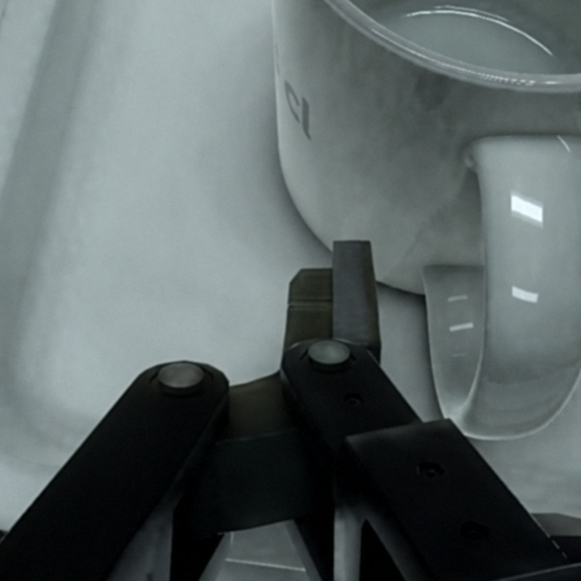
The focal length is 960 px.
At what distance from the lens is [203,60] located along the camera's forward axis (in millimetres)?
244

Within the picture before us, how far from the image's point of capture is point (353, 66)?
0.14 metres

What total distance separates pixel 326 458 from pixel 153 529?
0.02 metres

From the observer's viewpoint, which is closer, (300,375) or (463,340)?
(300,375)

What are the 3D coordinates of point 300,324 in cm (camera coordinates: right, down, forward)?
(0.1, 0.5, 14.2)

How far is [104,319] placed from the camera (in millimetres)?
222

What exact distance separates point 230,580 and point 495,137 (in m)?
0.12

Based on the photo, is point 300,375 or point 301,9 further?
point 301,9

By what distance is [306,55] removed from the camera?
15.7 centimetres

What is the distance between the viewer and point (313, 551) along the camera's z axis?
122 millimetres

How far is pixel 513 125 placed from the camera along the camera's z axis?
0.14 m

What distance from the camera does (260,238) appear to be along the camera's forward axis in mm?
228

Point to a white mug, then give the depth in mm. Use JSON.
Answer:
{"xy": [510, 0], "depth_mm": 233}

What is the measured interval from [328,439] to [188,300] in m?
0.12

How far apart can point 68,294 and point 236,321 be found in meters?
0.04

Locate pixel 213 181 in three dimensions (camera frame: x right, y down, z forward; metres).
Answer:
(-0.019, -0.027, 0.233)

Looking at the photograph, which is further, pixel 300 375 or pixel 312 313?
pixel 312 313

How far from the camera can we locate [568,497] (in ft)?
0.67
